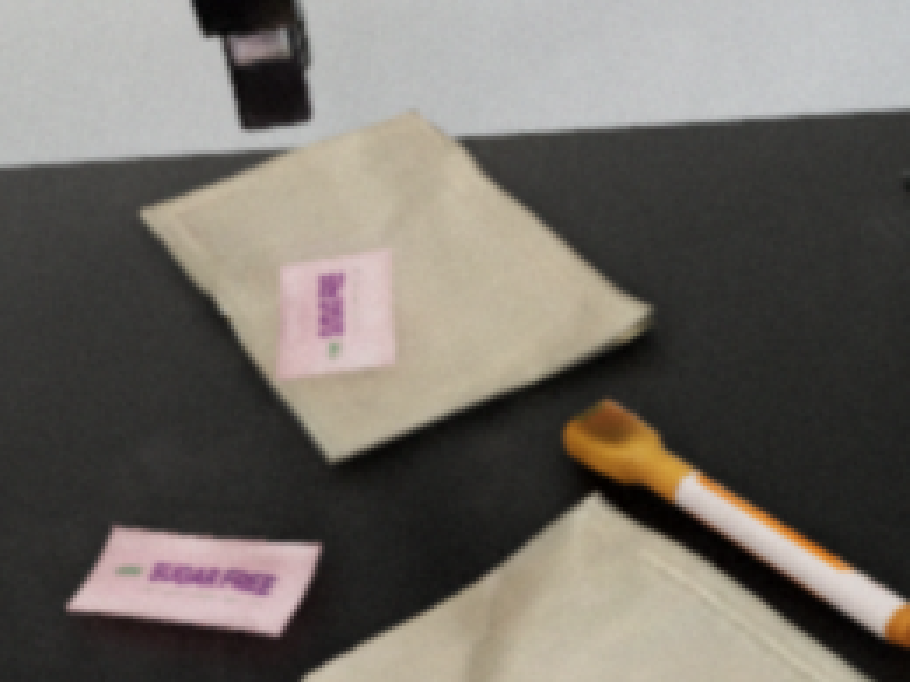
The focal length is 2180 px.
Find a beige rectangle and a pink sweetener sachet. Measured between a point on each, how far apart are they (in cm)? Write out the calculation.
Beige rectangle: at (498, 306), depth ≈ 66.7 cm
Pink sweetener sachet: at (348, 295), depth ≈ 67.8 cm
Gap in the image plane ≈ 4.6 cm
Depth gap = 67.8 − 66.7 = 1.1 cm
Total distance = √(gap in the image plane² + depth gap²) = √(4.6² + 1.1²) = 4.7 cm
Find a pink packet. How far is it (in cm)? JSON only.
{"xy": [176, 582], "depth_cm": 58.4}
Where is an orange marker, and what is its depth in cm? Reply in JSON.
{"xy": [708, 498], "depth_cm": 56.8}
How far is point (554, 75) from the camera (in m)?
1.760
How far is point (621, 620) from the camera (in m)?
0.546
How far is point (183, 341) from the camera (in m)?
0.683
